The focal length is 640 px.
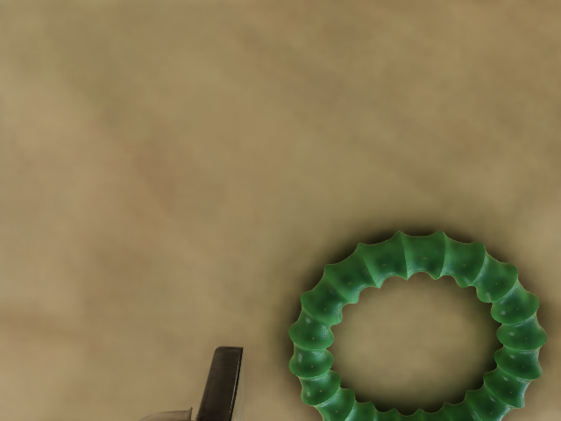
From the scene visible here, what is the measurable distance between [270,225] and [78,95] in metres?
0.05

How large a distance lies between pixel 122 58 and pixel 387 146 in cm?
6.3

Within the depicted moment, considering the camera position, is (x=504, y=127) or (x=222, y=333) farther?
(x=222, y=333)

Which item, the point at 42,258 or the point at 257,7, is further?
the point at 42,258

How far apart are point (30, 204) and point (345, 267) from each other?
0.257 feet

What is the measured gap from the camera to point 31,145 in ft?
0.49

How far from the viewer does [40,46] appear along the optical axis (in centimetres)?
14.1

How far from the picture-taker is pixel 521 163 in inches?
5.78

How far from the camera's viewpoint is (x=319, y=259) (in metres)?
0.16

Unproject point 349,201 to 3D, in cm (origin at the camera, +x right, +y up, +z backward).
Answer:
(1.6, 0.2, -15.2)

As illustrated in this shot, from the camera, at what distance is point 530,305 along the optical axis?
5.96 inches

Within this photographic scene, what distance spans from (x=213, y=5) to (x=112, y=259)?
2.64 inches

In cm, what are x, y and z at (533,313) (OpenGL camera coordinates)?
(6.0, -2.4, -15.0)

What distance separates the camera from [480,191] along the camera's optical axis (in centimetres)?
15.0

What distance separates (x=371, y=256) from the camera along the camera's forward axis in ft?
0.49

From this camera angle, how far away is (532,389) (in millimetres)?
170
